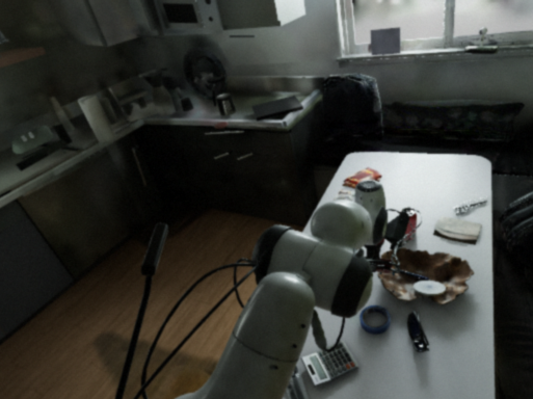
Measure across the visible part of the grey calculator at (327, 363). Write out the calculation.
Actual span ≈ 13.8 cm
Edge pixels: (308, 373), (350, 353)
Apparent span = √((350 - 308)² + (373 - 353)²) = 47 px
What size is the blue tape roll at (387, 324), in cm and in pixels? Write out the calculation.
Actual span ≈ 9.4 cm
Edge pixels: (360, 320), (390, 320)
Apparent span = 390 - 360 = 30 px
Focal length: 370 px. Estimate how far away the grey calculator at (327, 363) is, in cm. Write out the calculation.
Distance = focal length × actual span / apparent span = 370 × 13.8 / 47 = 108.6 cm
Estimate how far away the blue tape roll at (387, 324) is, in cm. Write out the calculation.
Distance = focal length × actual span / apparent span = 370 × 9.4 / 30 = 115.9 cm
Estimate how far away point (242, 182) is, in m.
2.76
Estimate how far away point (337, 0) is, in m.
2.48
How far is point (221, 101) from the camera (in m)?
2.46
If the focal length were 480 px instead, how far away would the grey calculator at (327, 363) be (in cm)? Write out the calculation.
Distance = focal length × actual span / apparent span = 480 × 13.8 / 47 = 140.9 cm
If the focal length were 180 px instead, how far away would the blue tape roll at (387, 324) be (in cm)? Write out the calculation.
Distance = focal length × actual span / apparent span = 180 × 9.4 / 30 = 56.4 cm
